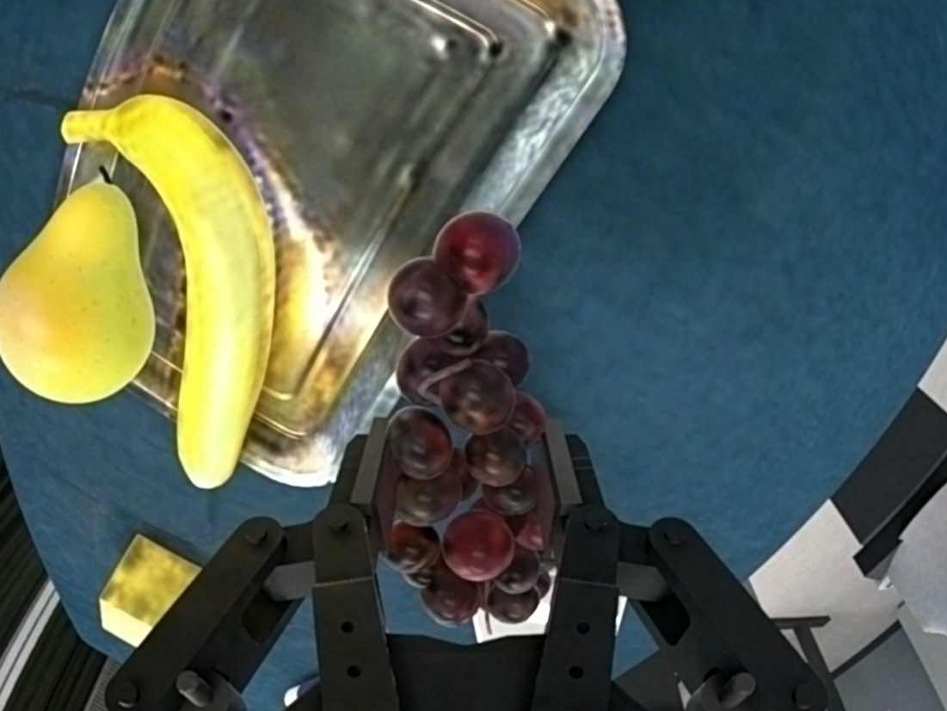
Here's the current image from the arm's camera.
The sideways correction needed to align the end effector with the yellow pear at (70, 326) is 140 millimeters to the left.
To be in line with the yellow banana at (232, 268), the fingertips should slide 84 millimeters to the left.
According to the wrist camera, the yellow banana at (232, 268) sits relative to the claw's center line at 44 millimeters up.
